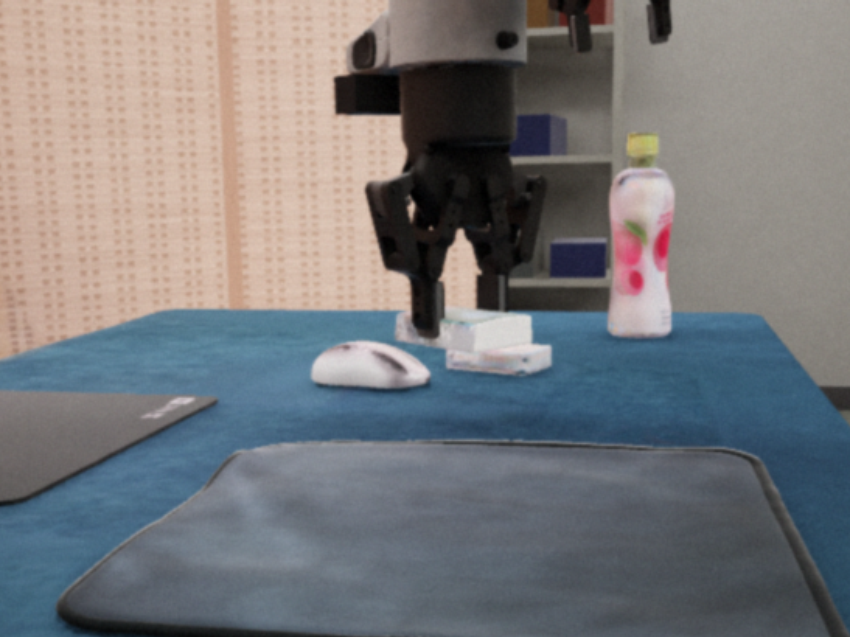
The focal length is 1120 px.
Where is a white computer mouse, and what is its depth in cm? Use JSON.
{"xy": [351, 370], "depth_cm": 89.8}
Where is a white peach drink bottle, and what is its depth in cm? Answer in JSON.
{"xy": [650, 317], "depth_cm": 113.7}
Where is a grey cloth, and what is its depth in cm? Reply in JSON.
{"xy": [378, 527], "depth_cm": 52.0}
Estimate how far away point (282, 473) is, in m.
0.622
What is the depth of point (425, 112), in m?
0.701
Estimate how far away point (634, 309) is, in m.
1.139
